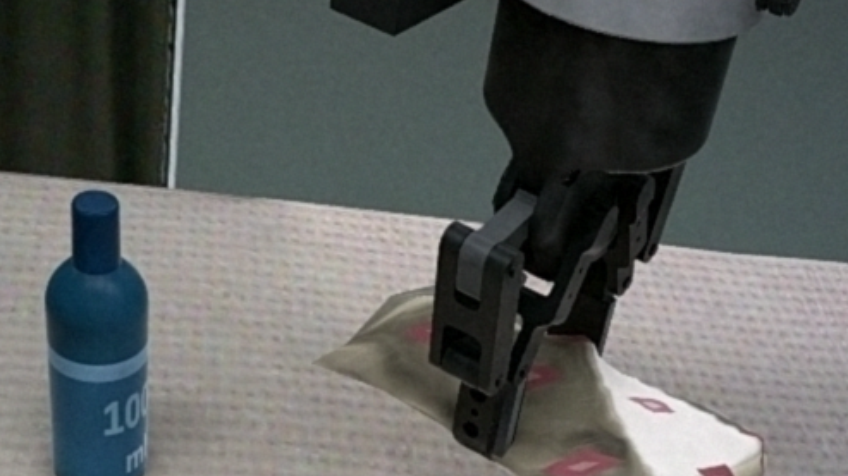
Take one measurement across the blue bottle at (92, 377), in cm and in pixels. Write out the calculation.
True size ≈ 4.2 cm
Edge pixels: (48, 377), (147, 377)
Apparent size = 147 - 48 = 99 px
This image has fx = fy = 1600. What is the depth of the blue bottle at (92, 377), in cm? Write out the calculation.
Distance = focal length * true size / apparent size = 1600 * 4.2 / 99 = 67.9 cm
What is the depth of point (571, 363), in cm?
59.2
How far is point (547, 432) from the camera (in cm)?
57.3
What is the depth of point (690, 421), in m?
0.589
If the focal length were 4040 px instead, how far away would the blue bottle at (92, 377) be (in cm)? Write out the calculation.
Distance = focal length * true size / apparent size = 4040 * 4.2 / 99 = 171.4 cm
